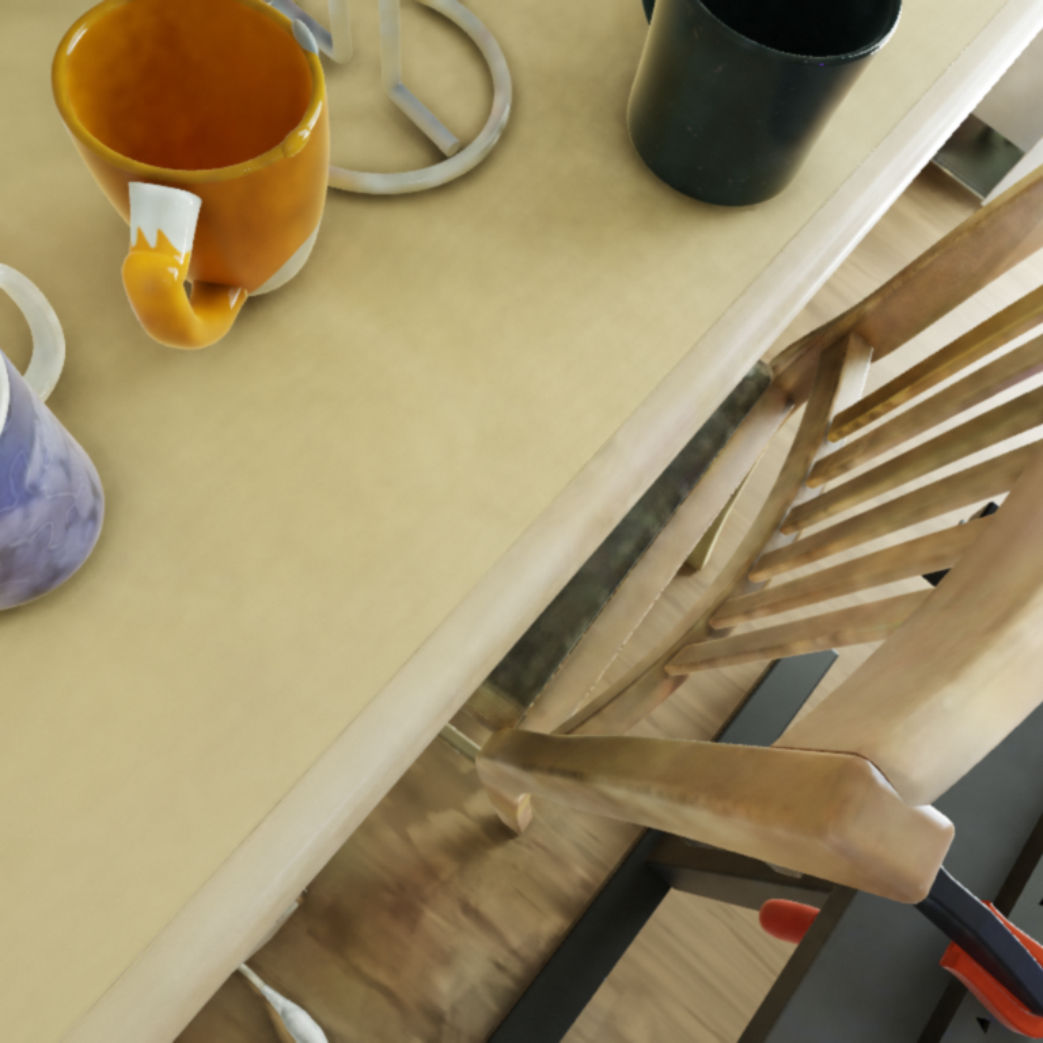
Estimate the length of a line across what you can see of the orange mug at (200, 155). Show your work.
Real size ~ 8.0 cm
Endpoints: (103, 192), (327, 108)
Size in pixels = sqrt((327 - 103)**2 + (192 - 108)**2) = 239 px
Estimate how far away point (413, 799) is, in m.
1.028
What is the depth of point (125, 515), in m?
0.319
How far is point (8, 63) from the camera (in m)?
0.376
